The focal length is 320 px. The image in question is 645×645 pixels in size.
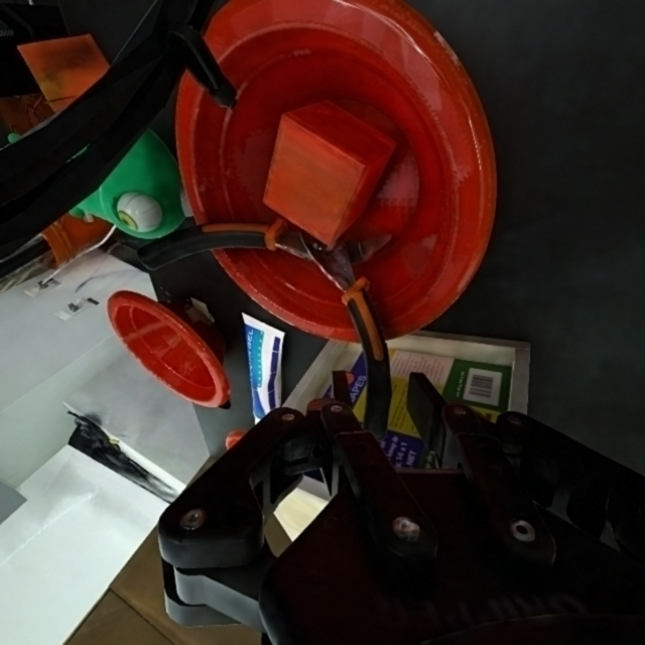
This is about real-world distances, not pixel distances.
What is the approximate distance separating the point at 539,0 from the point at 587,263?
0.381 feet

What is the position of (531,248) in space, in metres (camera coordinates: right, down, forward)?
(0.114, -0.040, 0.174)

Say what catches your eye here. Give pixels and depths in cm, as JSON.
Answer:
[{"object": "blue white toothpaste tube", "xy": [264, 346], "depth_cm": 32.8}, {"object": "empty red bowl", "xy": [199, 349], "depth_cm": 32.1}, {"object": "red block", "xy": [325, 158], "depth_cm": 14.7}]

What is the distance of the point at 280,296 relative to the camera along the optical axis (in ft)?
0.740

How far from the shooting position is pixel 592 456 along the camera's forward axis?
0.098 meters

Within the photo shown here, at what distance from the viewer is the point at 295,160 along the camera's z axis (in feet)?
0.505

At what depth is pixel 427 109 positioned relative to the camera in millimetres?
115

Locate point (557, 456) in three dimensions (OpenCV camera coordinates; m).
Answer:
(0.075, 0.043, 0.102)

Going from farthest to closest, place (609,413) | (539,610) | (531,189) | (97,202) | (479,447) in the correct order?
(97,202) → (609,413) → (531,189) → (479,447) → (539,610)

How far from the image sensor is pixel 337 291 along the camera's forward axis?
0.222 metres

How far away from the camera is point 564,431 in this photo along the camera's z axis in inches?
9.35

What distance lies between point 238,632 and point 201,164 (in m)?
0.724

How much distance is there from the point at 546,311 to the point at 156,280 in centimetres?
38.4

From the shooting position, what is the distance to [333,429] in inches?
4.24

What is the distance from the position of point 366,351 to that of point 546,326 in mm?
117

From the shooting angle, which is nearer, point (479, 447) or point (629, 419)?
point (479, 447)

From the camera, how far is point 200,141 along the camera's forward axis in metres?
0.174

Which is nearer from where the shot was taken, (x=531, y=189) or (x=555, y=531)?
(x=555, y=531)
